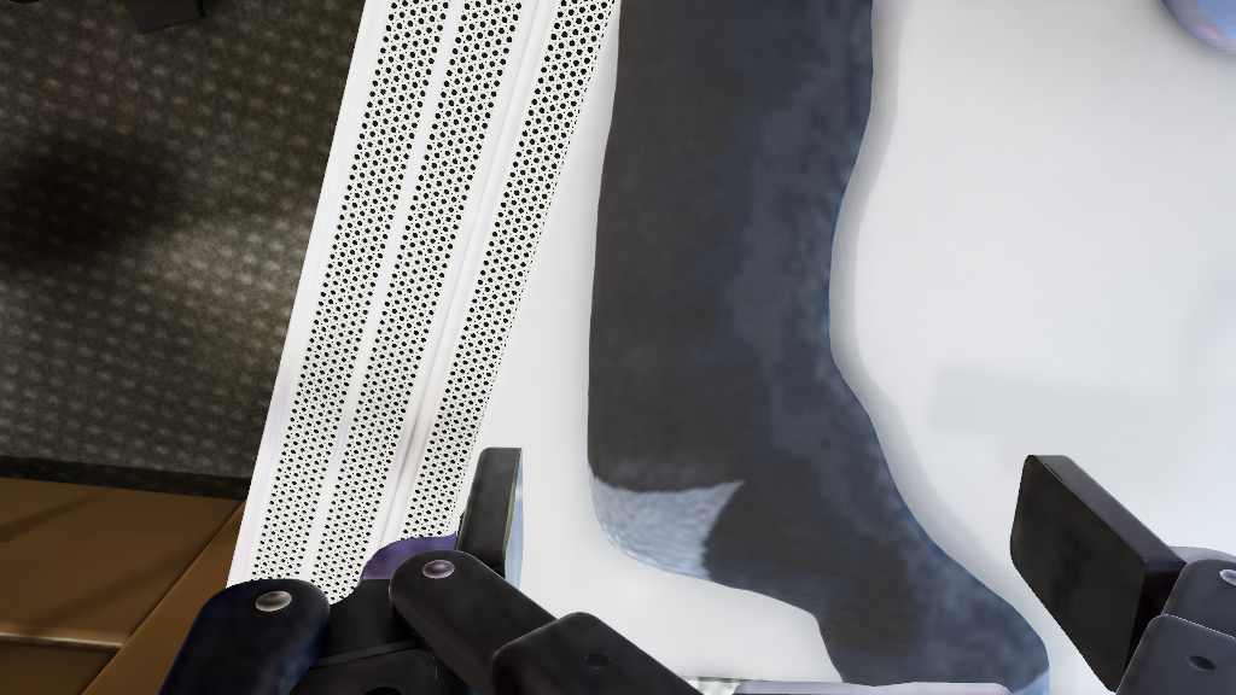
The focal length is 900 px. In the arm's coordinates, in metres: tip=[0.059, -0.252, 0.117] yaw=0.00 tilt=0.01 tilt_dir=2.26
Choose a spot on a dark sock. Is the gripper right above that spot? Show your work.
Dark sock: at (713, 422)
Where the gripper would land: (705, 324)
Gap right in the image ≈ 0.004 m
Gap up in the image ≈ -0.030 m
Image right, in the arm's axes = (cos(yaw), sin(yaw)) = (cos(0.00), sin(0.00)) = (1.000, 0.000)
Image up, in the arm's axes = (-sin(yaw), cos(yaw)) = (0.000, 1.000)
Move = gap right × image right + gap up × image up = 0.004 × (1.000, 0.000) + (-0.030) × (0.000, 1.000) = (0.004, -0.030) m
Goal = tip + move = (0.059, -0.252) + (0.004, -0.030) = (0.063, -0.282) m
Length of the move = √(0.004² + (-0.030)²) = 0.030 m
Lined up (within 0.02 m)? 0.030 ≥ 0.02, so no
